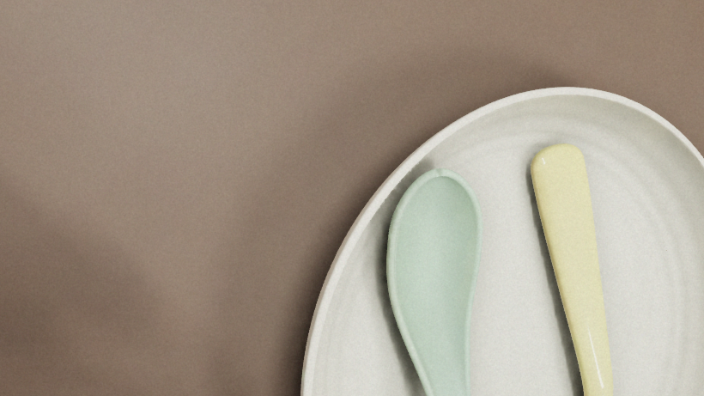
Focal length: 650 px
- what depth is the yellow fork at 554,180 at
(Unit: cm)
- 24 centimetres
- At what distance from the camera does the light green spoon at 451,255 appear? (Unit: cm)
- 23 centimetres
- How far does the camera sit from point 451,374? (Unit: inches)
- 9 inches
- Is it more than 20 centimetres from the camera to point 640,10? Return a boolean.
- true
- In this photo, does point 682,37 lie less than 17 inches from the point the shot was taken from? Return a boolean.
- true
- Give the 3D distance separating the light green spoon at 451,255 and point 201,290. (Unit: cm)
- 9 centimetres
